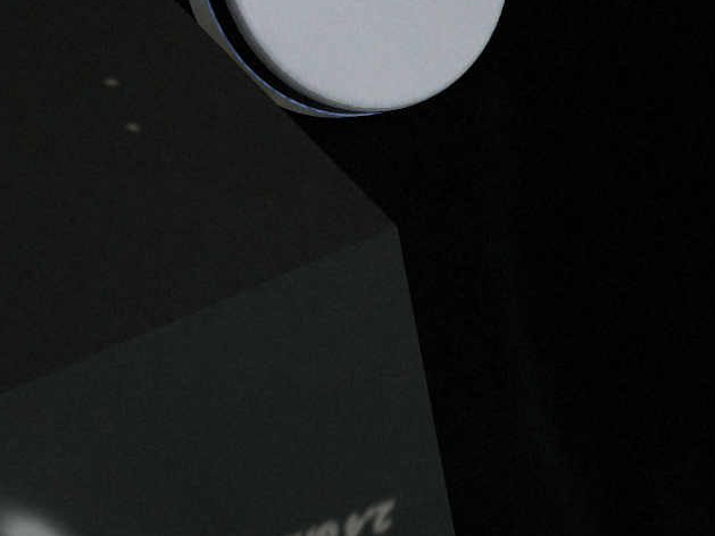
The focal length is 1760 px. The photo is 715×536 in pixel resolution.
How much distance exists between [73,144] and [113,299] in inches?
1.33

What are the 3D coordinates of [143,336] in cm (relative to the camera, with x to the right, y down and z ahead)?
(-3.4, 1.1, 27.7)

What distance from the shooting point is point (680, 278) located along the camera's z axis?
463 millimetres

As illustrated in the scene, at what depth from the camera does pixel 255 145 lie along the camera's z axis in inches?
12.10

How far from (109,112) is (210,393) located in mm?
55

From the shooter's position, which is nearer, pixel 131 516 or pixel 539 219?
pixel 131 516

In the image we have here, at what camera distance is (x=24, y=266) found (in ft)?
0.924

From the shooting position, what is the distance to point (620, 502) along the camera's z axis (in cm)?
45.6

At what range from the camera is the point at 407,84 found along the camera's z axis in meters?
0.396

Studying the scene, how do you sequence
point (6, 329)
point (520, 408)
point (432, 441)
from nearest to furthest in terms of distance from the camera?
point (6, 329) → point (432, 441) → point (520, 408)

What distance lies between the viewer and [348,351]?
0.300 metres

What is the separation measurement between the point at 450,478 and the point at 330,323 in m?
0.145

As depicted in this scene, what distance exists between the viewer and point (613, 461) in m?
0.455

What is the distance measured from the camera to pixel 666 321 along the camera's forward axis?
46.1 centimetres

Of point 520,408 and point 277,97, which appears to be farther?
point 520,408

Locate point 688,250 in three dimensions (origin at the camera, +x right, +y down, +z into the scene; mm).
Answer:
(87, -5, 464)

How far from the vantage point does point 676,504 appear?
465 millimetres

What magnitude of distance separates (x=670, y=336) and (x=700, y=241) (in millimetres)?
27

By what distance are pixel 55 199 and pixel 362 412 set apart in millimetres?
64

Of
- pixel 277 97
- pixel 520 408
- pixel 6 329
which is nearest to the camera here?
pixel 6 329

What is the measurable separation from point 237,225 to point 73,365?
1.54 inches

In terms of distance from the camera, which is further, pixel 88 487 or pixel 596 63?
pixel 596 63

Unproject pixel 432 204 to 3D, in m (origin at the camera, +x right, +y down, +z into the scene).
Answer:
(0.018, -0.015, 0.427)
